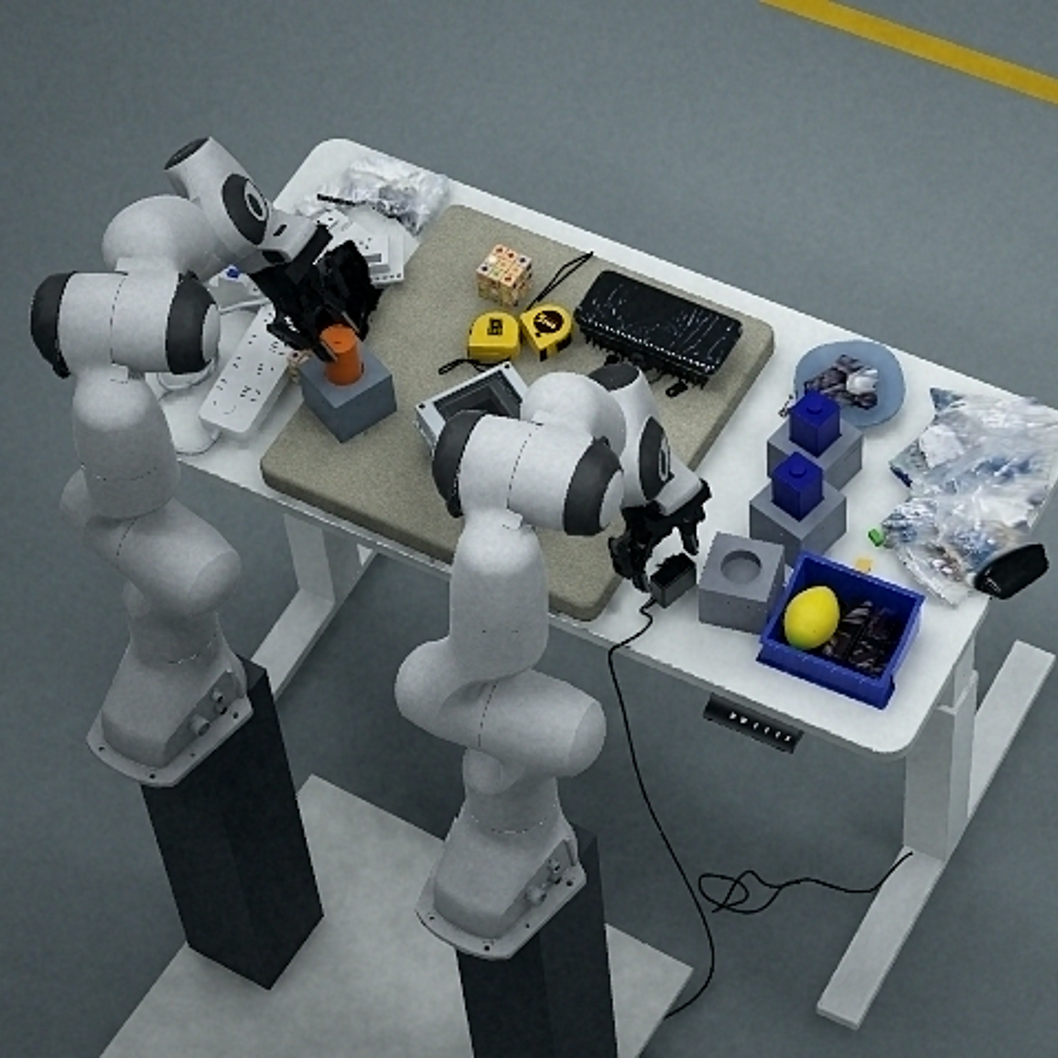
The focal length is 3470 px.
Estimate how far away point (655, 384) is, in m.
4.684
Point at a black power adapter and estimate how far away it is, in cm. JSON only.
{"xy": [666, 591], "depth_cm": 449.8}
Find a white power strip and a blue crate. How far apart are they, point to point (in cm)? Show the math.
White power strip: pixel (258, 380), depth ≈ 472.5 cm
Blue crate: pixel (792, 660), depth ≈ 445.0 cm
Gap in the image plane ≈ 80.8 cm
Depth gap = 472.5 - 445.0 = 27.5 cm
Total distance = √(gap in the image plane² + depth gap²) = √(80.8² + 27.5²) = 85.4 cm
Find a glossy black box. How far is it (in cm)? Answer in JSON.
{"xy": [633, 325], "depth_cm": 466.6}
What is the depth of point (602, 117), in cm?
599.0
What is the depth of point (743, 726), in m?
4.466
